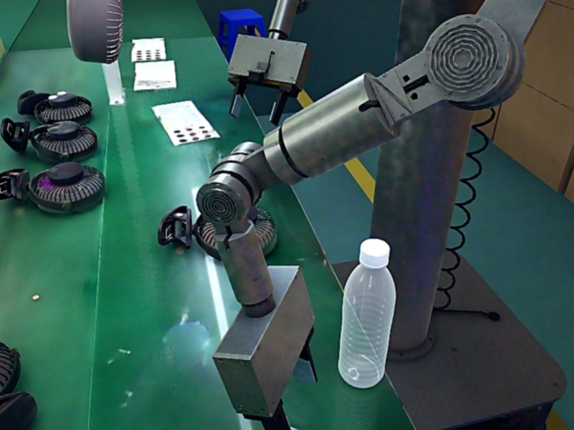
Looking at the black fan @ (55, 195) and the clear water bottle @ (362, 327), the camera sits closer to the clear water bottle.
The camera sees pixel (274, 304) at a depth of 56 centimetres.
The distance separating the white sheet @ (192, 121) and the black fan @ (55, 195) is roughly 50 centimetres.
